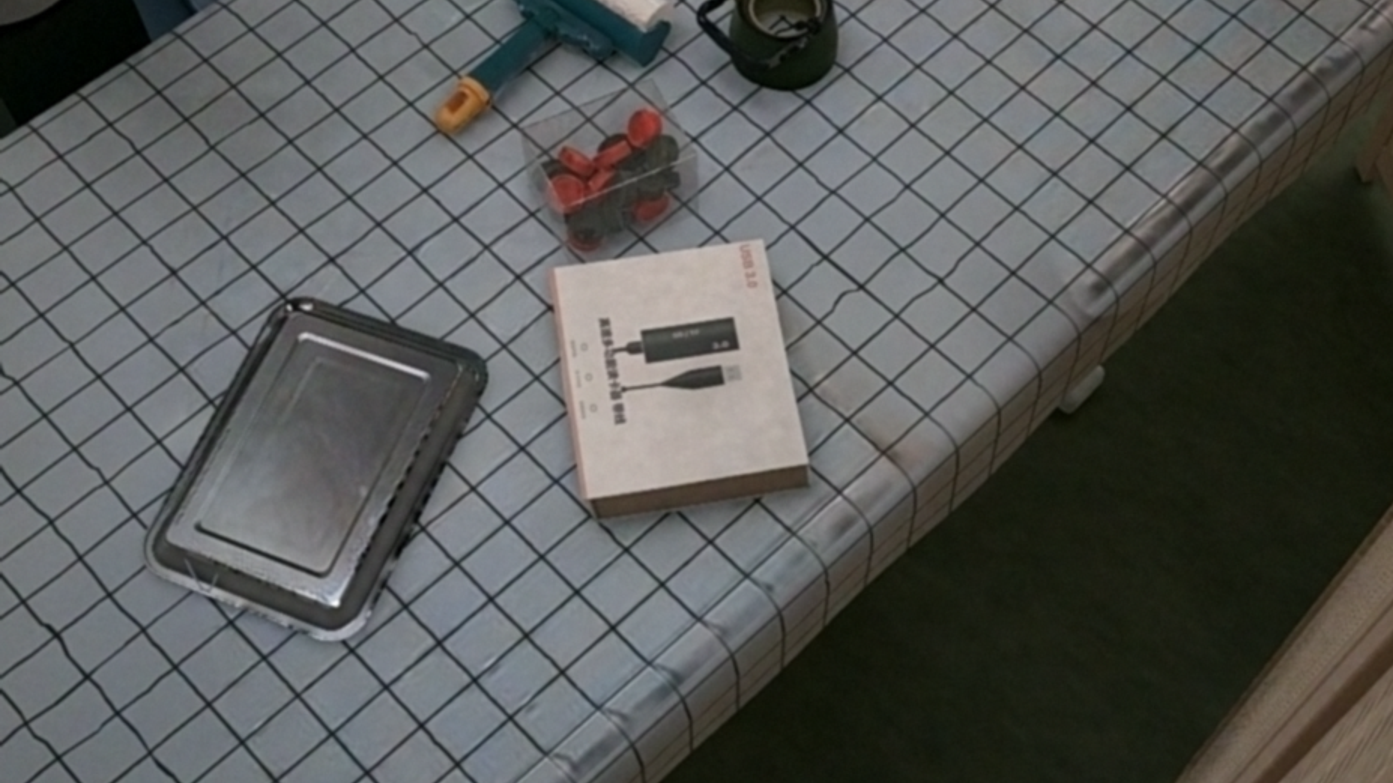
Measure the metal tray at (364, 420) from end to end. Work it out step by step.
Real span ≈ 24.6 cm
Edge pixels: (240, 608), (386, 321)
Span in pixels = sqrt((386 - 240)^2 + (608 - 321)^2) = 322 px
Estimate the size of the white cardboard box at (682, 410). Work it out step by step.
Real span ≈ 20.0 cm
Edge pixels: (657, 254), (699, 507)
Span in pixels = sqrt((699 - 657)^2 + (507 - 254)^2) = 256 px
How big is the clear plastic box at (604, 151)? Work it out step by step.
Real span ≈ 11.2 cm
Edge pixels: (585, 103), (640, 237)
Span in pixels = sqrt((640 - 585)^2 + (237 - 103)^2) = 145 px
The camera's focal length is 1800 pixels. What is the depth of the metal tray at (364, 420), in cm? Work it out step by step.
Depth = focal length * real span / span in pixels = 1800 * 24.6 / 322 = 137.5 cm
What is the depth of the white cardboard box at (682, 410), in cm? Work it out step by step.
Depth = focal length * real span / span in pixels = 1800 * 20.0 / 256 = 140.6 cm
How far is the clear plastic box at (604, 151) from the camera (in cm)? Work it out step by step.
Depth = focal length * real span / span in pixels = 1800 * 11.2 / 145 = 139.0 cm
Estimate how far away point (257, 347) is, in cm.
136.7
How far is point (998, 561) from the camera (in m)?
2.093
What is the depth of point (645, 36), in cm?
146.3
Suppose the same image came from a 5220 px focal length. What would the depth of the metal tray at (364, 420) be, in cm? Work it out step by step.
Depth = focal length * real span / span in pixels = 5220 * 24.6 / 322 = 398.8 cm
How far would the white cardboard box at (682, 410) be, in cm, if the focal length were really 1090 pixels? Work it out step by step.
Depth = focal length * real span / span in pixels = 1090 * 20.0 / 256 = 85.2 cm
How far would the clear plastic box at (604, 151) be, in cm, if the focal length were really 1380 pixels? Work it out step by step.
Depth = focal length * real span / span in pixels = 1380 * 11.2 / 145 = 106.6 cm
